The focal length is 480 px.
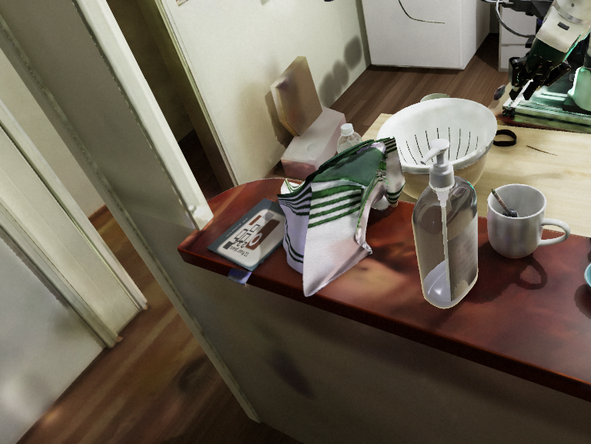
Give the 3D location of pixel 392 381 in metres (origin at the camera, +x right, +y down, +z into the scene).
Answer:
(0.204, 0.335, 0.995)

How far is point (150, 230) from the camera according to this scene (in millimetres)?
1139

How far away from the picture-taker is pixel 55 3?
743 mm

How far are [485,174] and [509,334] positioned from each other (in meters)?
0.592

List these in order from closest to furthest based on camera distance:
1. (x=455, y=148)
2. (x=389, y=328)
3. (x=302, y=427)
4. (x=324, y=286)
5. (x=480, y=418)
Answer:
1. (x=389, y=328)
2. (x=324, y=286)
3. (x=480, y=418)
4. (x=455, y=148)
5. (x=302, y=427)

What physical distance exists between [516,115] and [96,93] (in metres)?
1.146

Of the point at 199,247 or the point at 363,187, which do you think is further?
the point at 199,247

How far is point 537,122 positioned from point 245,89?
5.755ft

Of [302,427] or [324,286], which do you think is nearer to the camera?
[324,286]

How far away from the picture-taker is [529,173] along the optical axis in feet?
3.638

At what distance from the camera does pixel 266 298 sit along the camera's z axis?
105.2 cm

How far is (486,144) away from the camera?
3.163 feet

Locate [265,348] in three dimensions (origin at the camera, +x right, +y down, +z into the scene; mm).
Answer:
(-79, 335, 1269)

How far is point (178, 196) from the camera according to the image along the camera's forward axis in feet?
3.143

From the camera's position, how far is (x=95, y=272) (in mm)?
2176

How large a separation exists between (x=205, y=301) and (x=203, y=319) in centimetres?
13.1

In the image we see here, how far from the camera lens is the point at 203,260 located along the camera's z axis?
37.01 inches

